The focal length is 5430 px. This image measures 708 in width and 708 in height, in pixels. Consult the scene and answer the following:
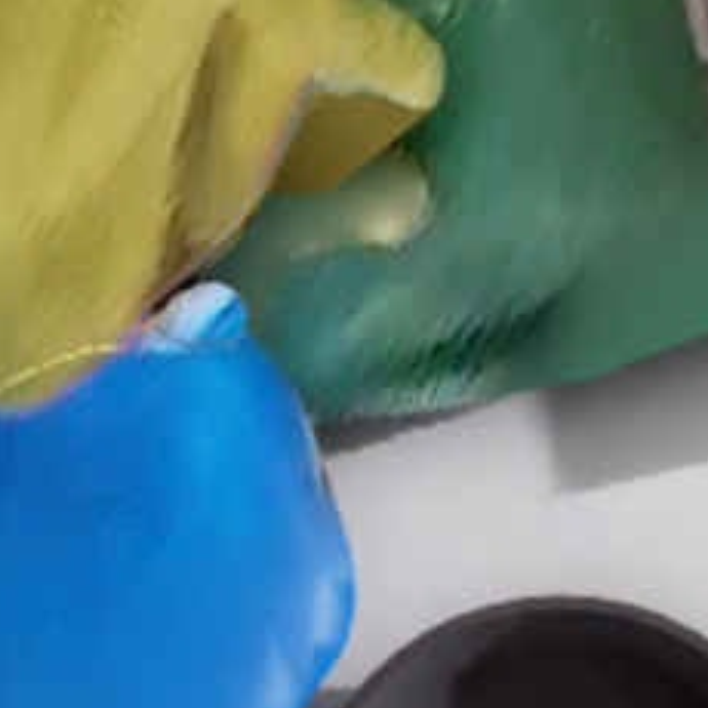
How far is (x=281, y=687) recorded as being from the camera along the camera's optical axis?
114.6 cm

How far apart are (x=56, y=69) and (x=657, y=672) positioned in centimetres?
18.7

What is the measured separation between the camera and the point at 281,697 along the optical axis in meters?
1.146

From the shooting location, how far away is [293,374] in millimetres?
1181

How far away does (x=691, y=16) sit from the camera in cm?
120.5

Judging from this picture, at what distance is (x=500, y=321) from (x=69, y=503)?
0.350ft

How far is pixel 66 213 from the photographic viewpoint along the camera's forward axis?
45.61 inches

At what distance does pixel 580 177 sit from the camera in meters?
1.188

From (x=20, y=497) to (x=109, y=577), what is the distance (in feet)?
0.084

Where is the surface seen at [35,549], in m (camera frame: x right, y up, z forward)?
(-0.067, -0.041, 1.139)

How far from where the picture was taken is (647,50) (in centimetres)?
119.6

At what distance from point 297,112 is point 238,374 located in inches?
2.27

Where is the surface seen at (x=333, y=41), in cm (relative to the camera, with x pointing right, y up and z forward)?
(-0.4, 6.7, 116.9)

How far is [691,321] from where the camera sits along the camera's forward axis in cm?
118.6

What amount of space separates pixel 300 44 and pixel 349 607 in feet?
0.399

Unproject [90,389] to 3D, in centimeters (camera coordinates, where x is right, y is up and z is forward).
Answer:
(-5.6, -0.8, 115.6)

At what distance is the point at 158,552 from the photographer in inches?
45.05

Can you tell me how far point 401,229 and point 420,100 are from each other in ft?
0.099
